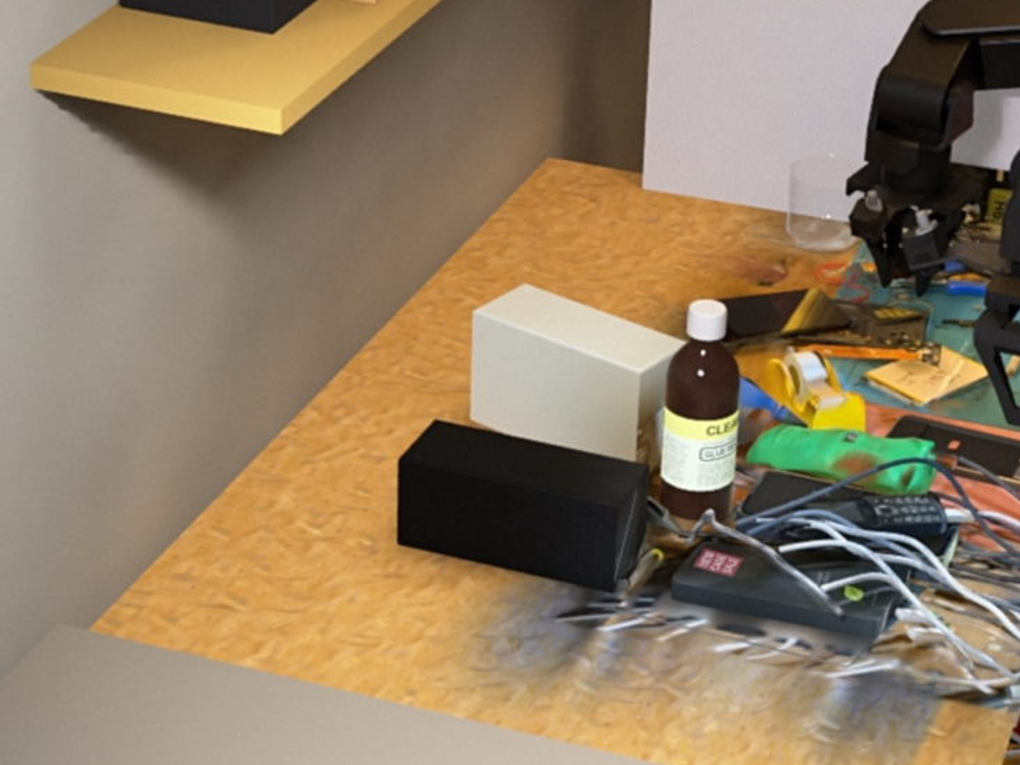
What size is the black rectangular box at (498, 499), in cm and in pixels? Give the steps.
Actual size ≈ 18.6 cm
Endpoints: (397, 477), (646, 532)
Size in the image = √((646 − 397)² + (532 − 477)²) = 255 px
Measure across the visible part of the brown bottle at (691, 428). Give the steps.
Actual size ≈ 5.5 cm
Endpoints: (663, 427), (736, 431)
Size in the image = √((736 − 663)² + (431 − 427)²) = 73 px
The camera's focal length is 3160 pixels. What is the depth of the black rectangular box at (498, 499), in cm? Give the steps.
Distance = focal length × actual size / size in the image = 3160 × 18.6 / 255 = 230.5 cm
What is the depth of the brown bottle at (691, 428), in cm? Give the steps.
Distance = focal length × actual size / size in the image = 3160 × 5.5 / 73 = 238.1 cm
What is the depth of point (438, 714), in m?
2.085
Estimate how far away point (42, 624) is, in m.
2.133
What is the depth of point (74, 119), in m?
2.030
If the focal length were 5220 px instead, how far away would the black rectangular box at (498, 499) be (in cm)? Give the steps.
Distance = focal length × actual size / size in the image = 5220 × 18.6 / 255 = 380.8 cm
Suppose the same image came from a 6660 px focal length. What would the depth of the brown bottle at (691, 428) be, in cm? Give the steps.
Distance = focal length × actual size / size in the image = 6660 × 5.5 / 73 = 501.8 cm
